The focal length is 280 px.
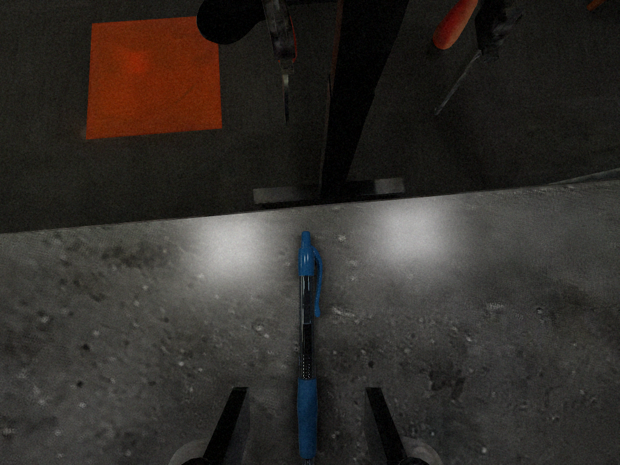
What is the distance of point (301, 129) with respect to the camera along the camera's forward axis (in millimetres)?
1256

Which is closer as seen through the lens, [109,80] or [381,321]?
[381,321]

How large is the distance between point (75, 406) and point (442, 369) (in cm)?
22.4

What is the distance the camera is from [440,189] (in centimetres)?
120.7

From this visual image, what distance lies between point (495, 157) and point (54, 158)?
6.449ft

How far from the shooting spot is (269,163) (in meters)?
1.228

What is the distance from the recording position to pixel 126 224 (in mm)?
186

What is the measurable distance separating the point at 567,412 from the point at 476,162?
1.282 meters

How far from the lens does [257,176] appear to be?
121.8cm

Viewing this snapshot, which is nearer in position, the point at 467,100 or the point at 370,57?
the point at 370,57

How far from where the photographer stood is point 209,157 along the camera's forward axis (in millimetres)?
1233

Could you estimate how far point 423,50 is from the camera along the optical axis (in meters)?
1.324

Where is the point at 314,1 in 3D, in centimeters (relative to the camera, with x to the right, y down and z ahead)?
(2.1, -108.0, 129.2)

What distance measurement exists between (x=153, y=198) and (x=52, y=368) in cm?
117.7

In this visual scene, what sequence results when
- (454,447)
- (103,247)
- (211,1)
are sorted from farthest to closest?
(211,1) → (103,247) → (454,447)

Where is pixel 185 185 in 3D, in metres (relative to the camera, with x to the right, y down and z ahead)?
(-0.545, -0.206, 1.211)

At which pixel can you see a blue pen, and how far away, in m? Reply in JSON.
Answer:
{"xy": [307, 404], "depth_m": 0.156}

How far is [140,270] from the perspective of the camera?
181mm
